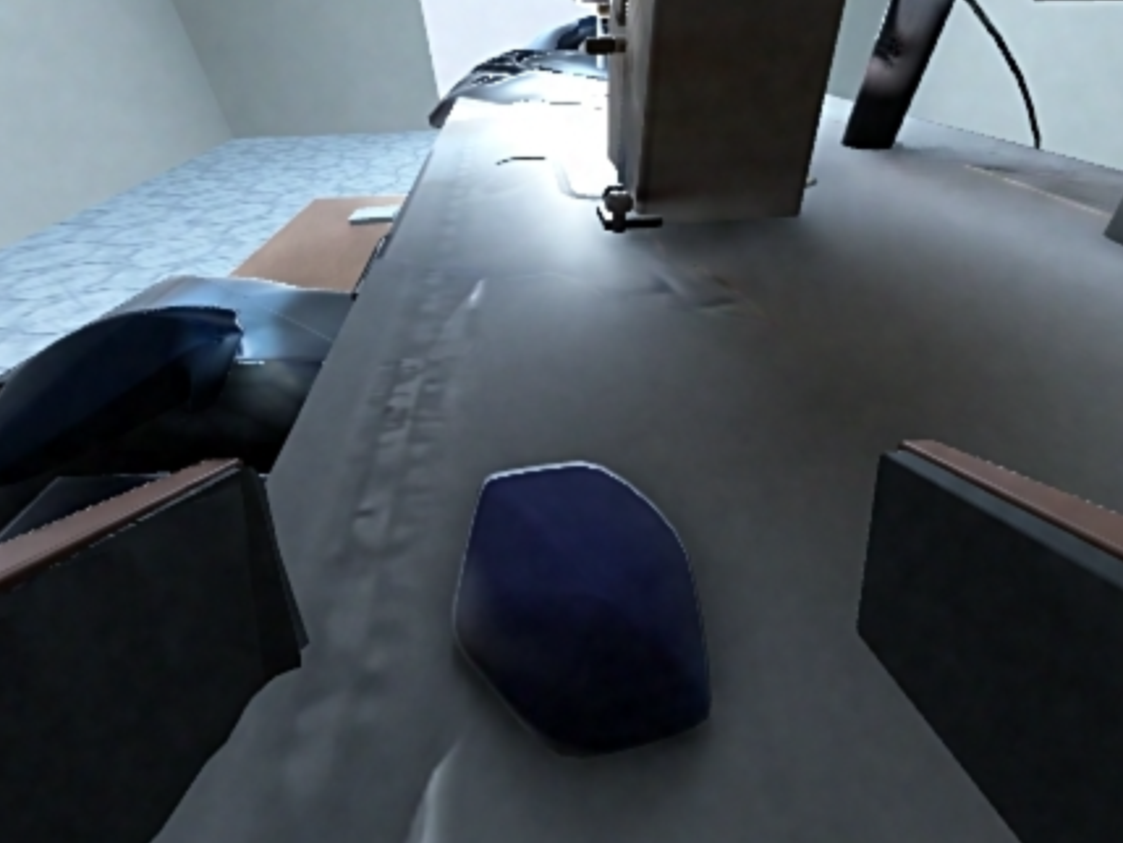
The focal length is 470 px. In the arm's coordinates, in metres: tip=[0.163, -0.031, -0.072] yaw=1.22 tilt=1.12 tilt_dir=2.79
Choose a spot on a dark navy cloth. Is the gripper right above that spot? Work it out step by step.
Dark navy cloth: at (106, 357)
Going straight down, the gripper lands at: (583, 641)
Error right in the picture ≈ -0.239 m
Error up in the picture ≈ 0.171 m
Picture right, in the arm's axes = (cos(yaw), sin(yaw)) = (cos(1.22), sin(1.22)) = (0.344, 0.939)
Picture up, in the arm's axes = (-sin(yaw), cos(yaw)) = (-0.939, 0.344)
Move = error right × picture right + error up × picture up = -0.239 × (0.344, 0.939) + 0.171 × (-0.939, 0.344) = (-0.243, -0.166) m
Goal = tip + move = (0.163, -0.031) + (-0.243, -0.166) = (-0.080, -0.197) m
Distance to move = √((-0.243)² + (-0.166)²) = 0.294 m
Lined up (within 0.02 m)? 0.294 ≥ 0.02, so no
